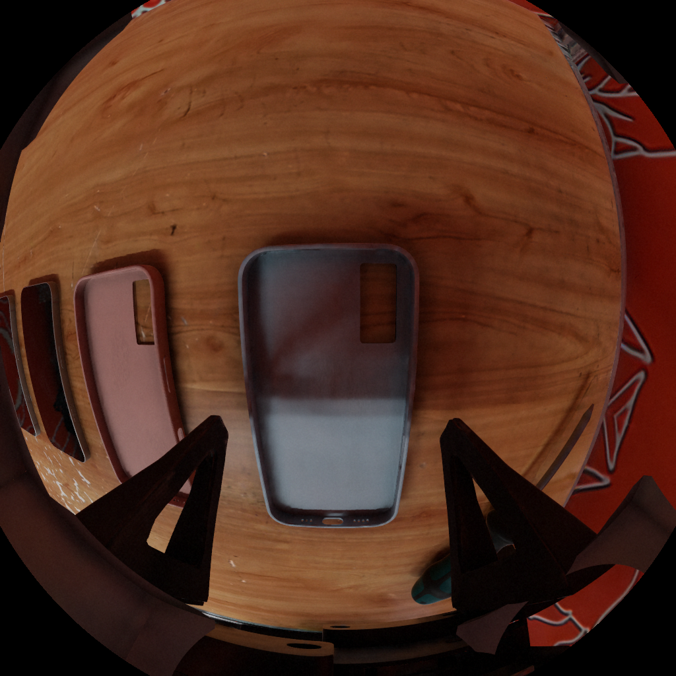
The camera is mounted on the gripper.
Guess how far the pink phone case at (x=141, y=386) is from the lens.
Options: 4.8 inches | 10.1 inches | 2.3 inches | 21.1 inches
4.8 inches
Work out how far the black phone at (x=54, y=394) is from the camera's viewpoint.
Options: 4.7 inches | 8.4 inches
4.7 inches
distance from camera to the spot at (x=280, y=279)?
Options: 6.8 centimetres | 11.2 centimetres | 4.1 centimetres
11.2 centimetres
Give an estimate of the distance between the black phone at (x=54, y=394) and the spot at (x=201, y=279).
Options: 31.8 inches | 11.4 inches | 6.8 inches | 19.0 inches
6.8 inches
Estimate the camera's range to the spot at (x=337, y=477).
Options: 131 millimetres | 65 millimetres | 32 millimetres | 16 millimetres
131 millimetres
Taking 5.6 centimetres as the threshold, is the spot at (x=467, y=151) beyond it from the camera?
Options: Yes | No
Yes
